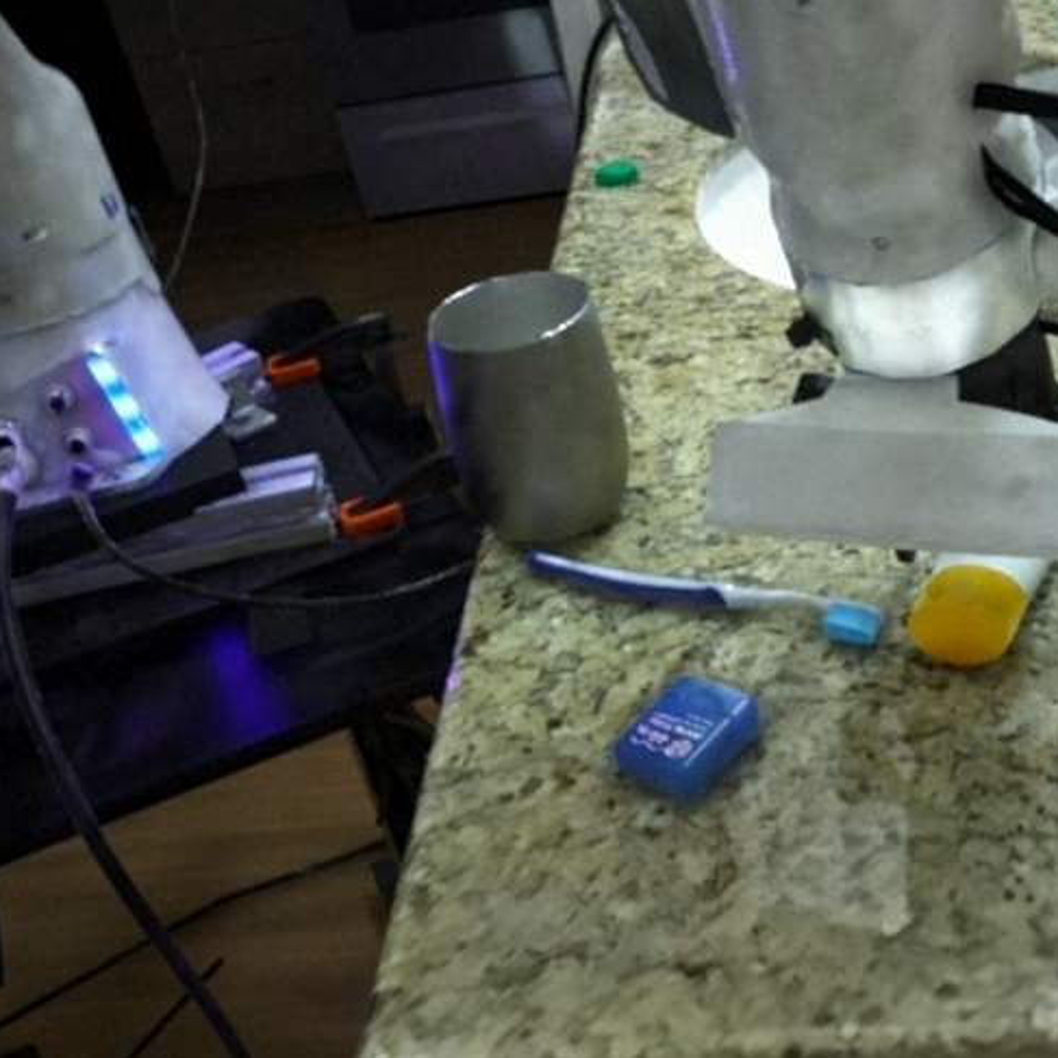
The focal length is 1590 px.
In reality, the silver metal cup at 518,476 is 8.5 cm wide.
Width-wise, the blue floss box at 707,726 comes in at 5.2 cm.
The silver metal cup at 518,476 has a depth from the camera of 74.7 cm.
The distance from the camera to the cord at 242,600 is 91.6 cm.
The distance between the lens and the blue floss box at 707,726 is 62.5 cm.
The vector from the cord at 242,600 to the blue floss box at 707,726 has a length of 39.7 cm.
